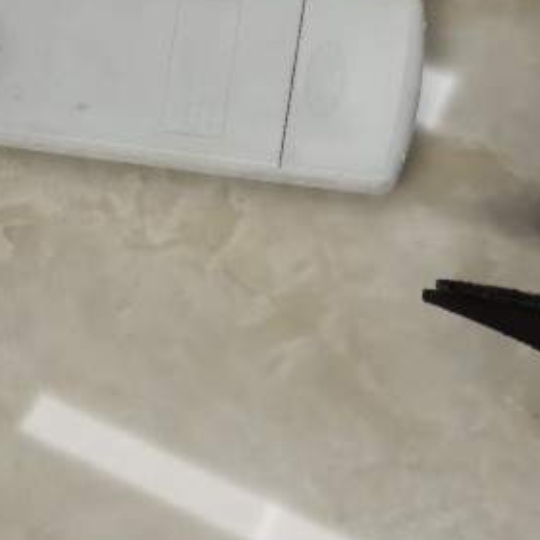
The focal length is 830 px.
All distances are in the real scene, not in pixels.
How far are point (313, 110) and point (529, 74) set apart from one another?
0.061m

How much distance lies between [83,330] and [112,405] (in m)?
0.025

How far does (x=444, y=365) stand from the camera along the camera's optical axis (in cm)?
23.2

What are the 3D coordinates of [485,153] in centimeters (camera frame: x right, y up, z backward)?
(5.9, 3.2, -23.1)

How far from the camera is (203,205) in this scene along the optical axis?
0.245m

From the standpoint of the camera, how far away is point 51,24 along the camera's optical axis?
0.764 ft

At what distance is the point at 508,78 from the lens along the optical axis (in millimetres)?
230

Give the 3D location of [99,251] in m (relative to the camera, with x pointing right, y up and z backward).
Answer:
(-0.052, 0.006, -0.250)

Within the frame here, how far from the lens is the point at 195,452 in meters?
0.244

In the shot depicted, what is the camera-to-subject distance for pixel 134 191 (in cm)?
24.8

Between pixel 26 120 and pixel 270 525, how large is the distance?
0.137 metres

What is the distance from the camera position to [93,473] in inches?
9.83

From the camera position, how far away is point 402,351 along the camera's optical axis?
23.4 cm
